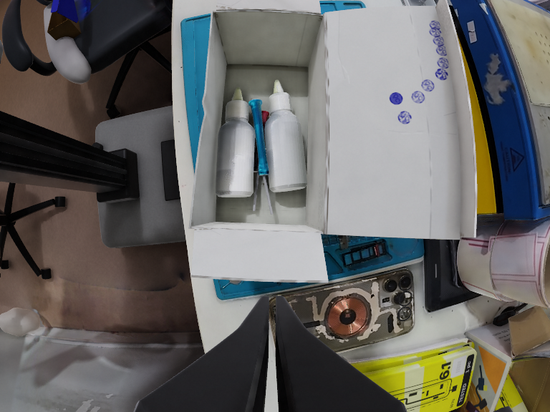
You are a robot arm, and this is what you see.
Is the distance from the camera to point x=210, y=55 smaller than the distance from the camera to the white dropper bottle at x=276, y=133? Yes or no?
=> yes
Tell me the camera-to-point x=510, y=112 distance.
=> 6.3 inches
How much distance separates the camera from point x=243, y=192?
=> 9.7 inches
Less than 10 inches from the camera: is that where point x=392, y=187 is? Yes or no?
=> yes
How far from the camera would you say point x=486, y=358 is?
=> 9.3 inches
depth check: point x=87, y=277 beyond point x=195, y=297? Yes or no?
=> yes
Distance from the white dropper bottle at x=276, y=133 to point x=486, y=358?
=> 13.8 inches
